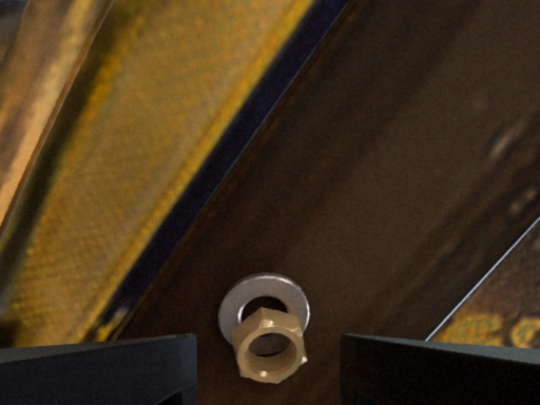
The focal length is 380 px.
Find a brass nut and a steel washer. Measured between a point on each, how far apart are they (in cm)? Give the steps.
Brass nut: pixel (266, 371), depth: about 9.2 cm
Steel washer: pixel (233, 306), depth: about 9.3 cm
Offset in the image plane: about 1.8 cm
Depth offset = 9.3 - 9.2 = 0.1 cm
Distance = sqrt(offset in the image plane^2 + depth offset^2) = sqrt(1.8^2 + 0.1^2) = 1.8 cm
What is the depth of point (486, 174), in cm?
9.3
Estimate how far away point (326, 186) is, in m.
0.090
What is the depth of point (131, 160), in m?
0.091
